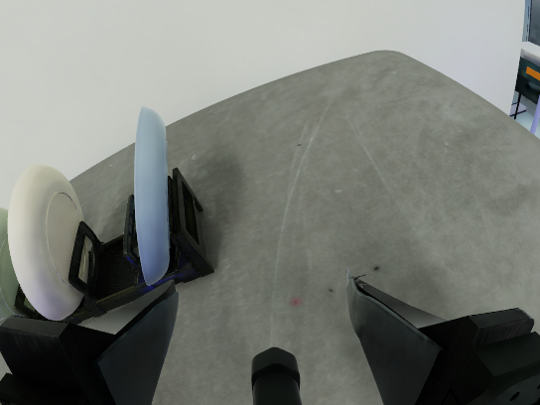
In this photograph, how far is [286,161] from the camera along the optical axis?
1.441 feet

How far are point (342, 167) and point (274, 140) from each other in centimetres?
13.6

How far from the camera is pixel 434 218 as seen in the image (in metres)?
0.30

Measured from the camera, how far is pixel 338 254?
309mm

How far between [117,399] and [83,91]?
672mm

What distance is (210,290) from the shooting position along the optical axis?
321 millimetres

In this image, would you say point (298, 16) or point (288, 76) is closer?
point (298, 16)

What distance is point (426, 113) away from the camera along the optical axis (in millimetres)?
439

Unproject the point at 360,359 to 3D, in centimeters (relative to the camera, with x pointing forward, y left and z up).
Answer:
(22.8, -8.0, -13.6)

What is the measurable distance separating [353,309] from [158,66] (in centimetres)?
62.6

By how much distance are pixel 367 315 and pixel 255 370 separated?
0.239 feet

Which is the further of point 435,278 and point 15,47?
point 15,47

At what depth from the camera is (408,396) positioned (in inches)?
2.86

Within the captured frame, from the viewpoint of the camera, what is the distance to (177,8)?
50.0cm

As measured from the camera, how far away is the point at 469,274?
0.25m

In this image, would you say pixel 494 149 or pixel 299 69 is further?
pixel 299 69

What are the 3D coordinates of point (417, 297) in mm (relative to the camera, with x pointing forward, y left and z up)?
(251, -141, -87)
